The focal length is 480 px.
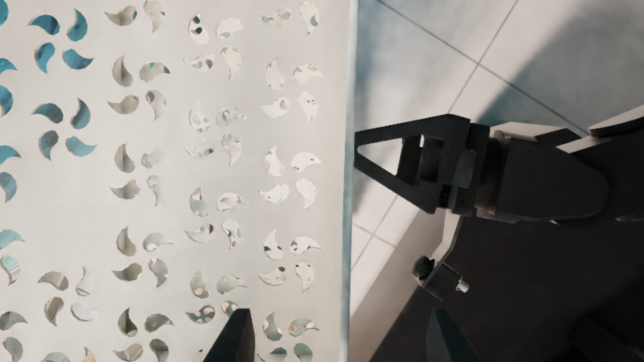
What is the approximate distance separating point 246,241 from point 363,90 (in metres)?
0.821

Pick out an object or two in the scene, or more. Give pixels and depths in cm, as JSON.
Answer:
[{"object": "white perforated shelf", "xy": [89, 218], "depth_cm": 16.1}]

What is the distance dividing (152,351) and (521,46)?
0.954 meters

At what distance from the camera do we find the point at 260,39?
15.5 centimetres

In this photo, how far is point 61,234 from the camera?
0.162 m

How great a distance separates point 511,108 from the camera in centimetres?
96.3

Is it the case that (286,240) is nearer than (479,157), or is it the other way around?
(286,240)

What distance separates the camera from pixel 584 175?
343 millimetres

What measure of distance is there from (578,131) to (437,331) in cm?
100.8

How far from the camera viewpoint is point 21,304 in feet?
0.536

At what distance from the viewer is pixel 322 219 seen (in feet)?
0.519

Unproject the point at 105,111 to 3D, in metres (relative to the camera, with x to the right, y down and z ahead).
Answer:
(-0.070, -0.022, 0.159)

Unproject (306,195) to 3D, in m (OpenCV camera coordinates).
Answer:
(-0.013, 0.013, 0.415)

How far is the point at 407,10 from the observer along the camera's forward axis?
0.928 m

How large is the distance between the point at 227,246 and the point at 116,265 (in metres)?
0.038

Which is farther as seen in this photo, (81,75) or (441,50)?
(441,50)

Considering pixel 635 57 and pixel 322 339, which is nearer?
pixel 322 339

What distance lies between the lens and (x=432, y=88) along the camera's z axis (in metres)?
0.953
